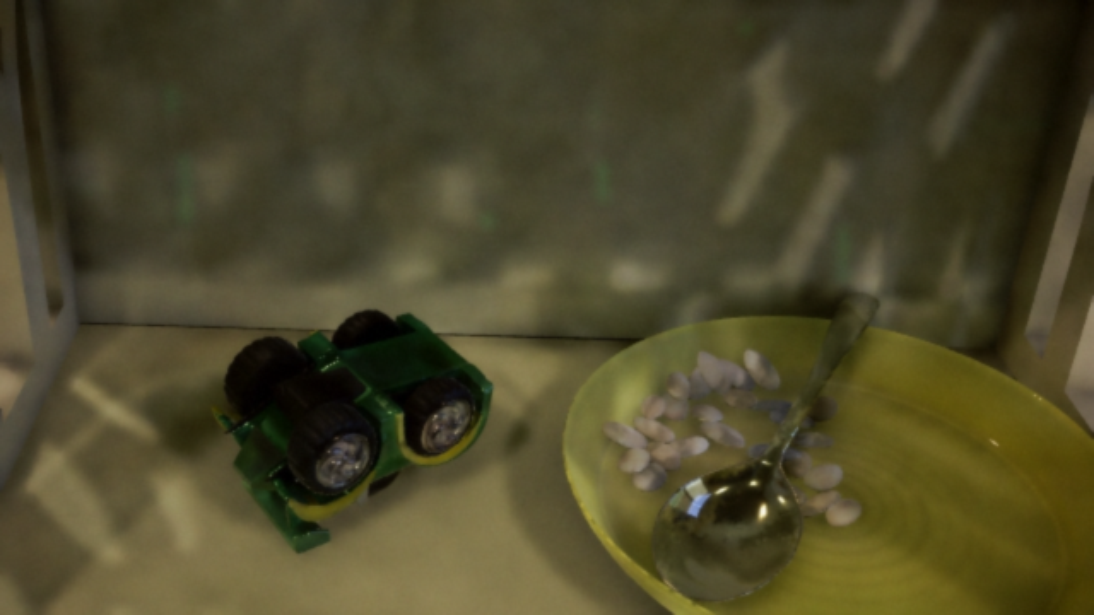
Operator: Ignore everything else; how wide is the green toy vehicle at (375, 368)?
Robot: 5.5cm
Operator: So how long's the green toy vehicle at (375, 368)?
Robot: 8.0cm
